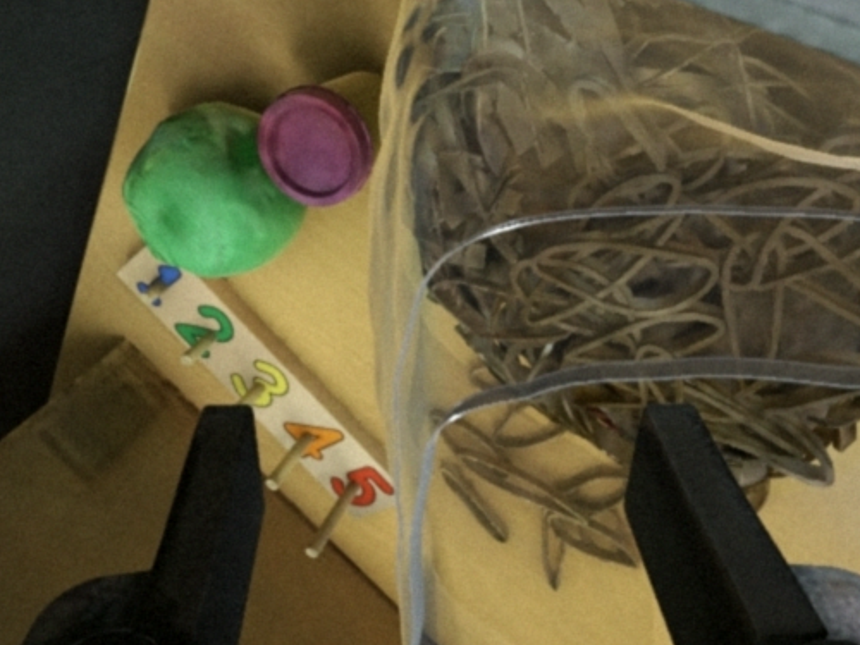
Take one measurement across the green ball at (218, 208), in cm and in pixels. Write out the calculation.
True size ≈ 7.8 cm
Edge pixels: (168, 116), (252, 271)
Size in the image = √((252 − 168)² + (271 − 116)²) = 176 px
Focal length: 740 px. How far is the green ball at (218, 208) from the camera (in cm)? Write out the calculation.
Depth = focal length × true size ÷ size in the image = 740 × 7.8 ÷ 176 = 32.8 cm
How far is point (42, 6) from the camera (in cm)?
35.2
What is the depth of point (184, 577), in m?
0.080
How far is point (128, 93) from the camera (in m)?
0.390
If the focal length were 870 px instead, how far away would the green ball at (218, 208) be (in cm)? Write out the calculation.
Depth = focal length × true size ÷ size in the image = 870 × 7.8 ÷ 176 = 38.6 cm
